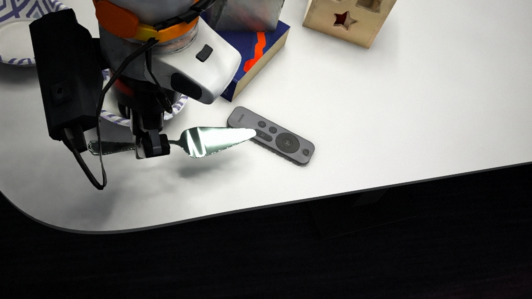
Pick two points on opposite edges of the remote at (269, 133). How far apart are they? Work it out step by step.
Real size ≈ 14.2 cm
Edges: (230, 113), (311, 156)
Apparent size = √((311 - 230)² + (156 - 113)²) = 92 px
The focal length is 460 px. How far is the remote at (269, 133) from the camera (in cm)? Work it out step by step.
Distance = focal length · real size / apparent size = 460 · 14.2 / 92 = 71.0 cm
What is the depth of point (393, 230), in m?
1.61
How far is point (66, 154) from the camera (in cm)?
61.4
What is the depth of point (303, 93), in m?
0.79
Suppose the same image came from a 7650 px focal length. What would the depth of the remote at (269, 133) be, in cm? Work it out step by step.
Distance = focal length · real size / apparent size = 7650 · 14.2 / 92 = 1180.8 cm
